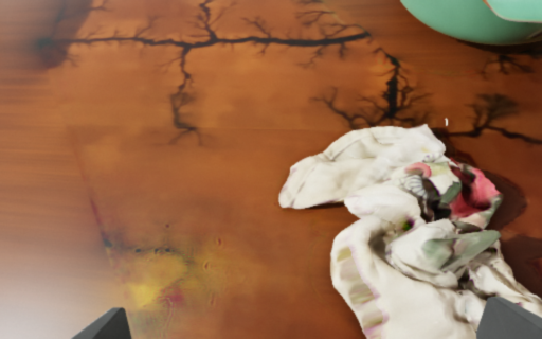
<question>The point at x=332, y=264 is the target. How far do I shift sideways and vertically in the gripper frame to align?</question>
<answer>right: 0.046 metres, then down: 0.135 metres</answer>
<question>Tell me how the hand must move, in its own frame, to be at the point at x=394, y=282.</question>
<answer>right: 0.083 metres, then down: 0.116 metres, then forward: 0.140 metres</answer>
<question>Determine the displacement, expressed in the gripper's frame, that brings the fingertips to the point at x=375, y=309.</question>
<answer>right: 0.073 metres, then down: 0.144 metres, then forward: 0.141 metres</answer>
